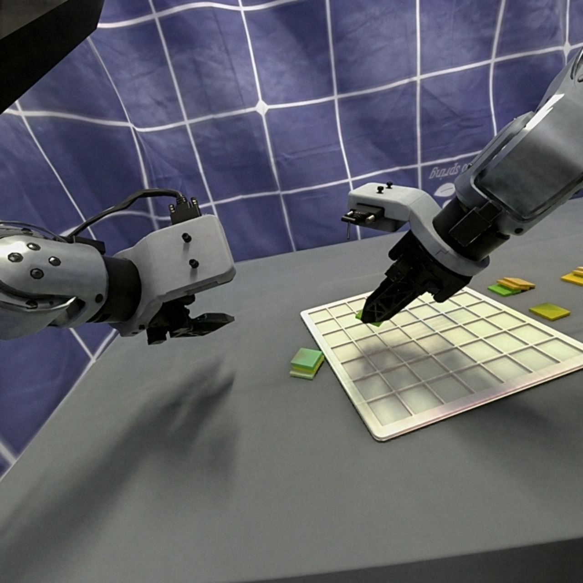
**Please report the distance between the lens and the spot at 479,579.
(a) 19cm
(b) 3cm
(c) 6cm
(d) 11cm**
a

**Which is farther away in this picture, the spot at 405,466 or the green tile near 304,361?
(a) the spot at 405,466
(b) the green tile near 304,361**
b

**How far is the spot at 405,466 to the green tile near 304,361?
(a) 14cm
(b) 20cm**
a

**How far back from the lens is the spot at 468,352?
(a) 57cm
(b) 31cm**
b

**Determine whether the spot at 144,564 is located at a distance greater than 50cm from the camera.
(a) No
(b) Yes**
a

